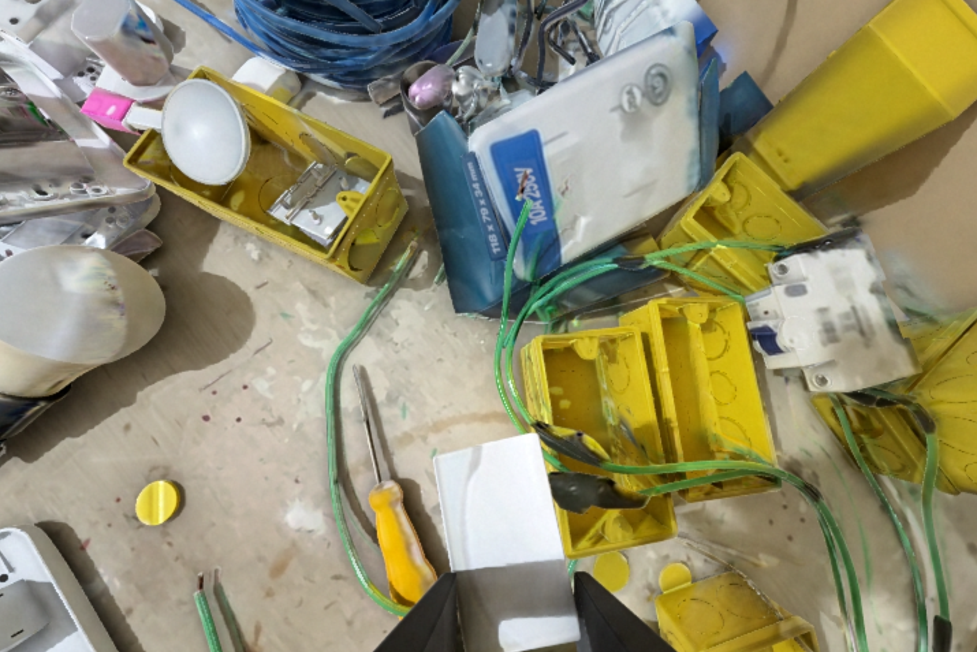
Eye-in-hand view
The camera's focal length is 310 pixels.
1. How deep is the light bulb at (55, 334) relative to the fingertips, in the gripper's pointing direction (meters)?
It's 0.060 meters.
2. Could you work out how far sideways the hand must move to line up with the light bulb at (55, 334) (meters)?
Roughly 0.190 meters to the left.
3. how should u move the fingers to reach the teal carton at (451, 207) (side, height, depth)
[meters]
The teal carton at (451, 207) is 0.030 meters to the left, 0.128 meters up and 0.099 meters forward.
